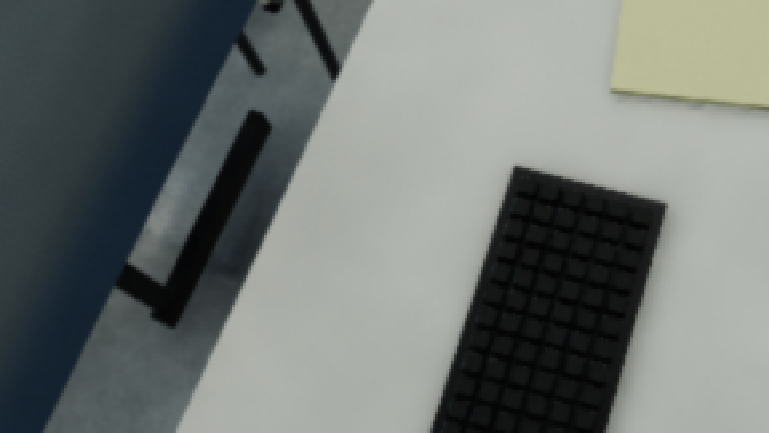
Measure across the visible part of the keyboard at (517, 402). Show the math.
True span: about 12.8 cm
Opposite edges: (446, 382), (605, 428)
Span in pixels = sqrt((605 - 446)^2 + (428 - 382)^2) = 166 px
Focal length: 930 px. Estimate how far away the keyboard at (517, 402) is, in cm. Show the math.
Distance = focal length * true span / span in pixels = 930 * 12.8 / 166 = 71.7 cm
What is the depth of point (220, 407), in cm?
74.0
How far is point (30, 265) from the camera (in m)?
0.880
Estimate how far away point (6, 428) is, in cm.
95.7
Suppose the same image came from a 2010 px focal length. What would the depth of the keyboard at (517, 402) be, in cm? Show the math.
Distance = focal length * true span / span in pixels = 2010 * 12.8 / 166 = 155.0 cm
